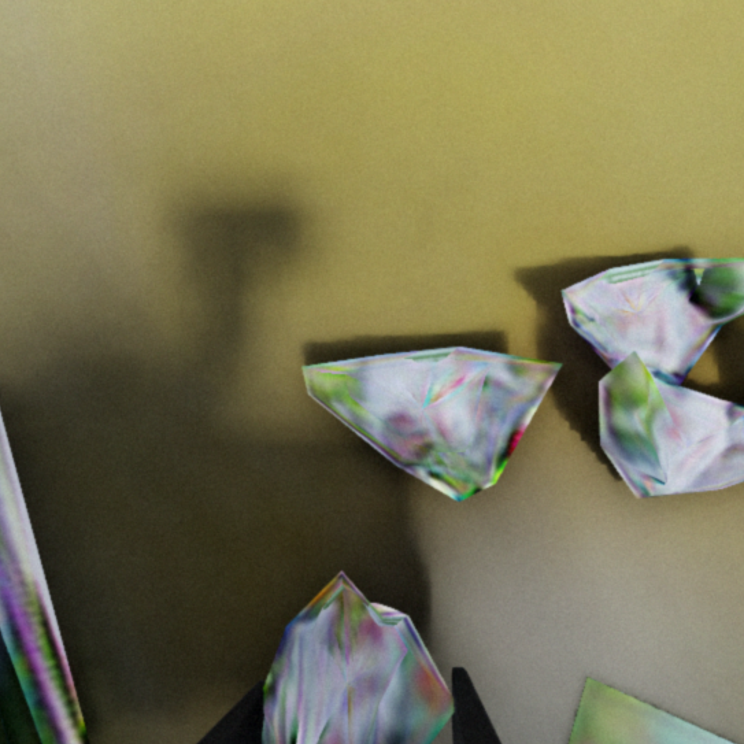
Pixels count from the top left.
lateral offset of the crumpled paper @ x=429, y=422 from the gripper fingers, in cm? -> right by 1.7 centimeters
What vertical jog, in the gripper frame, puts the fingertips in line with the crumpled paper @ x=429, y=422, in cm? -> up by 6.0 centimeters
Would moving the gripper 8 centimeters in its pointing direction leave it still before the crumpled paper @ x=429, y=422? Answer yes or no. -> no
